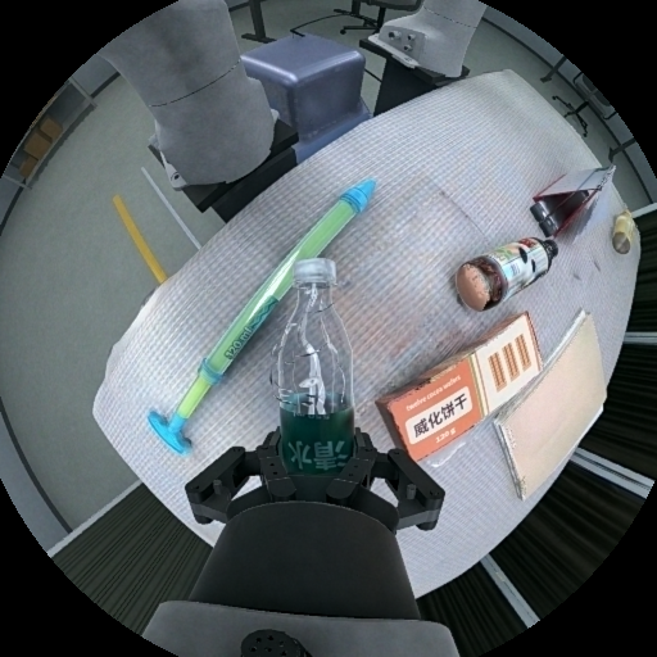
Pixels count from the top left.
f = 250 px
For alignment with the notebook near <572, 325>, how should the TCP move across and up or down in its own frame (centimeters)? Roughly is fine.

Right: 42 cm and up: 9 cm.

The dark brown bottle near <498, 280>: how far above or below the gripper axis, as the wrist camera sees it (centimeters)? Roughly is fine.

Up: 14 cm.

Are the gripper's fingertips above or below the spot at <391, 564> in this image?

Above.

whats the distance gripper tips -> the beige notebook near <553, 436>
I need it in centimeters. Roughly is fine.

Approximately 40 cm.

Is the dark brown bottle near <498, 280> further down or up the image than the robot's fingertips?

Up.

